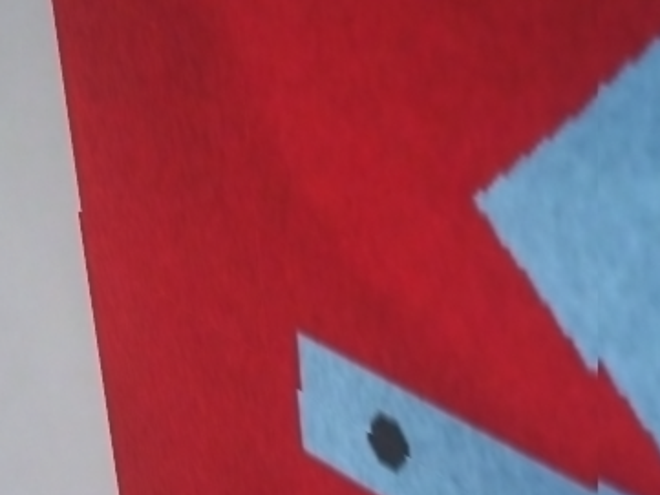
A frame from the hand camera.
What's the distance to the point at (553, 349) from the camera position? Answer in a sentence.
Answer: The camera is 0.195 m from the point at (553, 349).
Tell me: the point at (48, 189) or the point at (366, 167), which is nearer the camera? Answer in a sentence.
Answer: The point at (366, 167) is closest.
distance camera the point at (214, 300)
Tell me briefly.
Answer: Estimated at 0.267 m.
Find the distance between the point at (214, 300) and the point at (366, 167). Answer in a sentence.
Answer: The distance is about 0.059 m.
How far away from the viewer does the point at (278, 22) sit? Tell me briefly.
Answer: Looks like 0.225 m.
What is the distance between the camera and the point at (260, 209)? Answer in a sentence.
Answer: The point at (260, 209) sits about 0.243 m away.
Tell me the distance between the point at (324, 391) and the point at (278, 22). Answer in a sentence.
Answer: I get 0.055 m.
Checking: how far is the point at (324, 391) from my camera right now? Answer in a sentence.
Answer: The camera is 0.242 m from the point at (324, 391).
